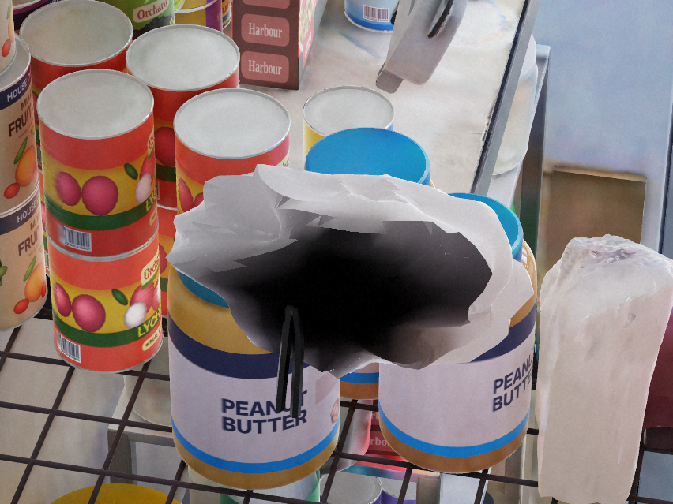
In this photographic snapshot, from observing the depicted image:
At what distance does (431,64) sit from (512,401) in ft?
0.957

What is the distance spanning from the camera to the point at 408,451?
2.092 meters

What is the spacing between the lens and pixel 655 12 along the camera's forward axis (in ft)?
11.421

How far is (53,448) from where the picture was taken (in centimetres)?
278.3

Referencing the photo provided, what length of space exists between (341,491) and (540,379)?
1.201 m

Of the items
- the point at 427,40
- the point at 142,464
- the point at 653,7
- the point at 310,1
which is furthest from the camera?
the point at 653,7

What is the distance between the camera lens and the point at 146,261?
213.6 centimetres

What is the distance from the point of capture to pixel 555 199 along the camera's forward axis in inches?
144.49

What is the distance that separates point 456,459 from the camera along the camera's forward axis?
2.081 meters

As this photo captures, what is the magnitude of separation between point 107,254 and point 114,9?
0.194 meters

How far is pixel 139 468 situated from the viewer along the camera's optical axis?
3.185 metres

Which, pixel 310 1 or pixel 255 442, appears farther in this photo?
pixel 310 1

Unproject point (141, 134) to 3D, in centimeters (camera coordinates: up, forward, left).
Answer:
(8.5, 206.3, 14.1)

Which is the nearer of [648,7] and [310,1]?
[310,1]

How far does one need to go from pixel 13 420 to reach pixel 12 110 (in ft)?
1.907

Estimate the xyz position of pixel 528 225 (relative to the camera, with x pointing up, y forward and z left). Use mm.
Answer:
(33, 3668, -247)

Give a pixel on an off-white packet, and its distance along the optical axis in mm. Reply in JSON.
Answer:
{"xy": [579, 395], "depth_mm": 2006}

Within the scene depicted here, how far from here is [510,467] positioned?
3935 mm
